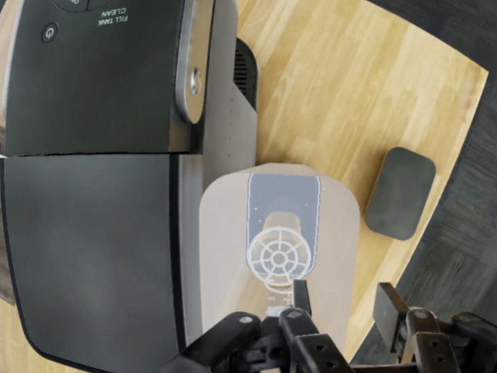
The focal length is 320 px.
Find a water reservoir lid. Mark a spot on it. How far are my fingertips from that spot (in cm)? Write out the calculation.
Where the fingertips would meet: pixel (340, 298), depth ≈ 16.7 cm
Water reservoir lid: pixel (400, 187), depth ≈ 41.2 cm
Forward = object depth - fingertip depth = 41.2 - 16.7 = 24.5 cm
Right of the fingertips ≈ 12.1 cm
Down from the fingertips ≈ -7.6 cm
Straight-line distance = √(forward² + right² + down²) = √(24.5² + 12.1² + (-7.6)²) = 28.4 cm
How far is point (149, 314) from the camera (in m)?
0.142
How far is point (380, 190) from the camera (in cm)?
41.3
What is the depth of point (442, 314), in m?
1.266
